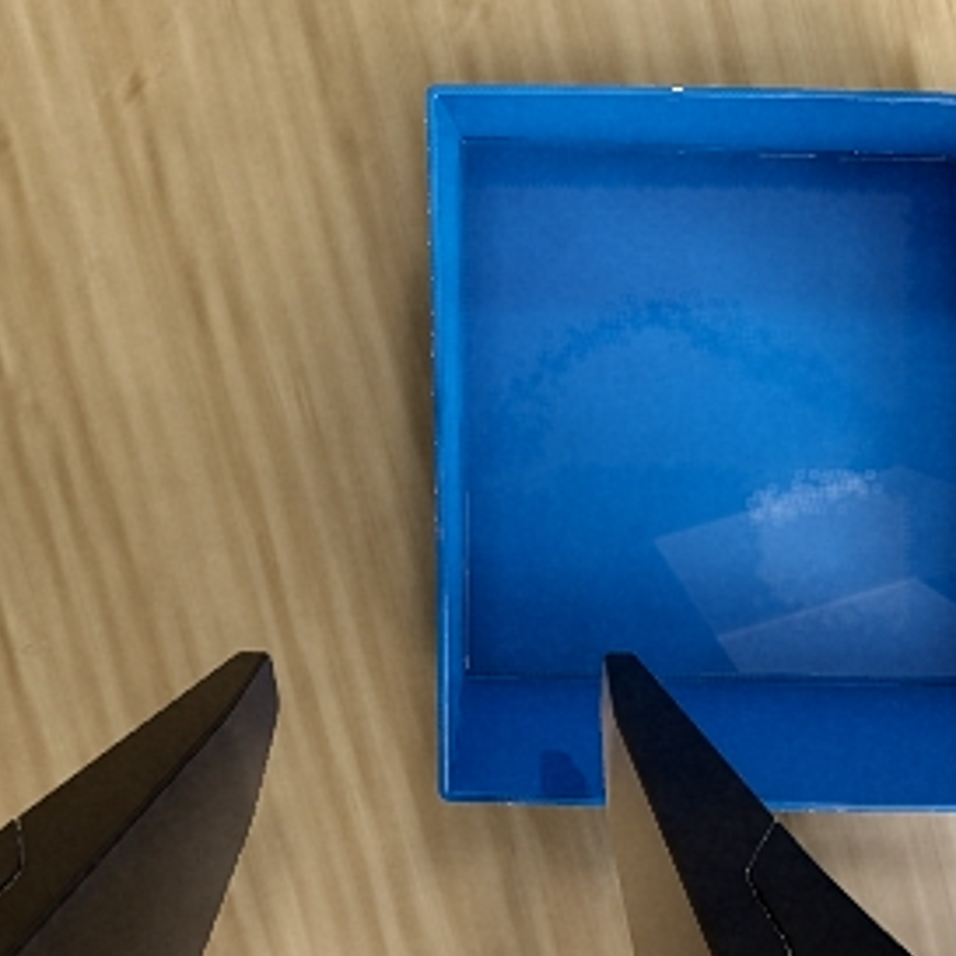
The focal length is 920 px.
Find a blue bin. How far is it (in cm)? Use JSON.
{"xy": [922, 548], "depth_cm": 18.3}
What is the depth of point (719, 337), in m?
0.180
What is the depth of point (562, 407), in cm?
18.0
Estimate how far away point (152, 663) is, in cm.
18.4
